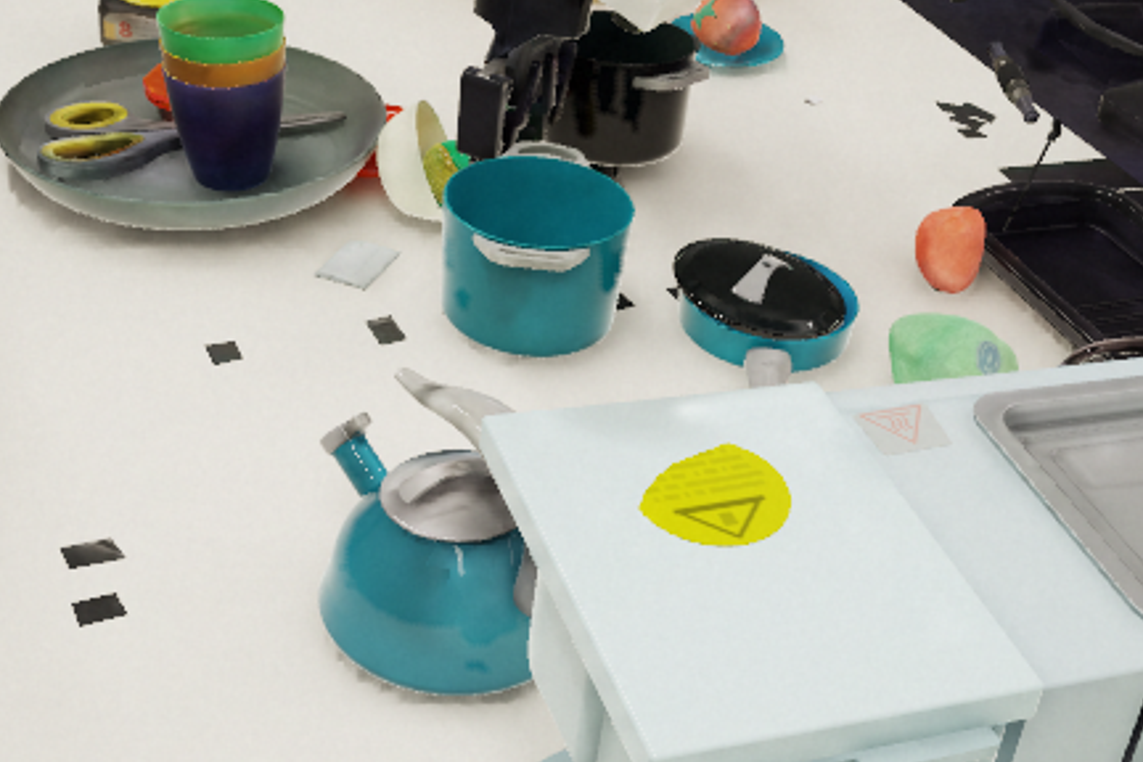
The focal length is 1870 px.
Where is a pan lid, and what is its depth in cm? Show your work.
Location: (705, 276)
Endpoints: (675, 262), (843, 318)
Span in pixels = sqrt((843 - 675)^2 + (318 - 262)^2) = 177 px
Real span: about 11.1 cm
Depth = focal length * real span / span in pixels = 1870 * 11.1 / 177 = 117.3 cm
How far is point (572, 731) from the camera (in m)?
0.650
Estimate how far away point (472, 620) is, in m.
0.848
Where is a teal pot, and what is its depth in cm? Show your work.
Location: (504, 271)
Endpoints: (442, 247), (626, 252)
Span in pixels = sqrt((626 - 442)^2 + (252 - 247)^2) = 184 px
Real span: about 10.9 cm
Depth = focal length * real span / span in pixels = 1870 * 10.9 / 184 = 110.8 cm
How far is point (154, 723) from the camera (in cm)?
82.8
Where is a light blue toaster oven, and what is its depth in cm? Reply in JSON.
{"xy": [967, 683], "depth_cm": 61.1}
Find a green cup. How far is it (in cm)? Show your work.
Location: (247, 22)
Endpoints: (158, 27), (283, 27)
Span in pixels = 283 - 158 = 125 px
Real span: about 7.4 cm
Depth = focal length * real span / span in pixels = 1870 * 7.4 / 125 = 110.7 cm
